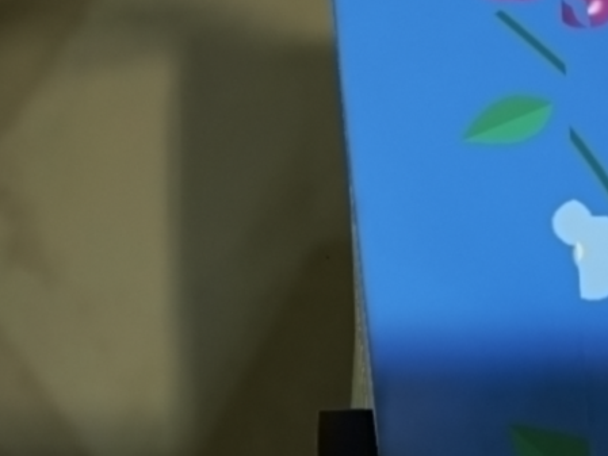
Q: Could you estimate how far the point at 87,397 is from the camera, in centimeters?
A: The point at 87,397 sits about 36.3 centimetres away.
Q: Of the point at 110,305 and the point at 393,343, which lies nearer to the camera?
A: the point at 393,343
Q: Tell me the distance from the viewpoint to the point at 210,122. In centimeters, please.
A: 38.9 centimetres.
Q: Tell me how far into the scene the point at 18,72 sits, measured from the camera. In centimeters, please.
A: Looks like 39.6 centimetres.
